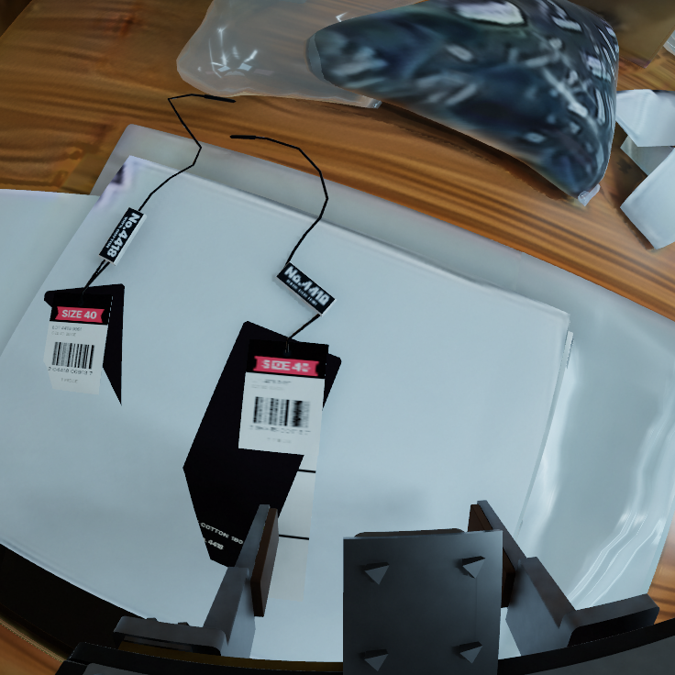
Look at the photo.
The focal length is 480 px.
Which has more distance from the camera: the point at (555, 597) or the point at (137, 596)? Answer in JSON. -> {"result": "point at (137, 596)"}
distance from camera to the point at (392, 563) in meters? Answer in JSON. -> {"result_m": 0.073}
Give the depth of the point at (337, 351) relative to the camera. Answer in meters. Answer in JSON. -> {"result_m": 0.220}
For this photo, is the point at (669, 256) or the point at (591, 661) closer to the camera? Answer in JSON. -> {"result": "point at (591, 661)"}
What's the camera's distance to the point at (525, 161) in meters? Answer in JSON. -> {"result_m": 0.260}
